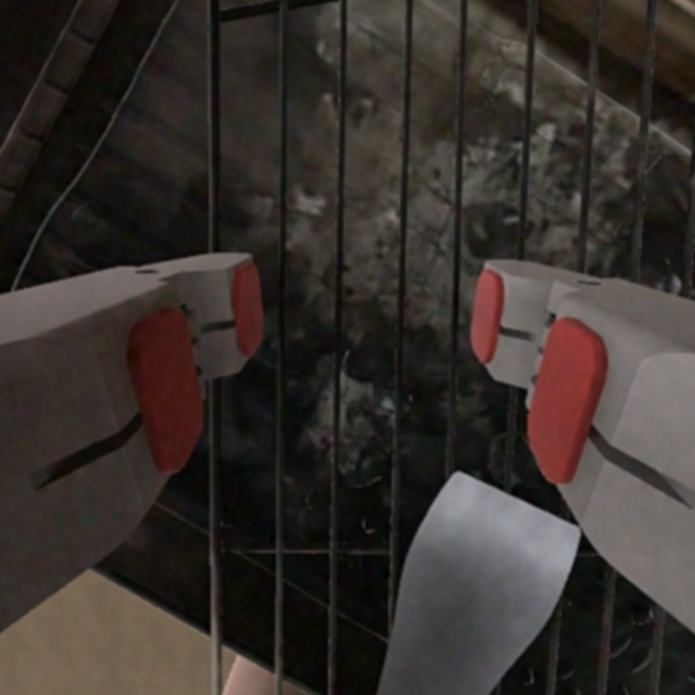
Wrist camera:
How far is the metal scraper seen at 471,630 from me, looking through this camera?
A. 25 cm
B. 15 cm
B

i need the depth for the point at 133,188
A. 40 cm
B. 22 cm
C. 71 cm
B

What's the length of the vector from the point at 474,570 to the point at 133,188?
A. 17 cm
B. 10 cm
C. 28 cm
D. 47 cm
C

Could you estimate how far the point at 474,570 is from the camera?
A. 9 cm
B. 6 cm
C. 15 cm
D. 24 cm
C

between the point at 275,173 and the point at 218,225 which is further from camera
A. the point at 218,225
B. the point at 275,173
B

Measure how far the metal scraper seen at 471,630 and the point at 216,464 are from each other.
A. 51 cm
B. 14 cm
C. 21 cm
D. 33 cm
B

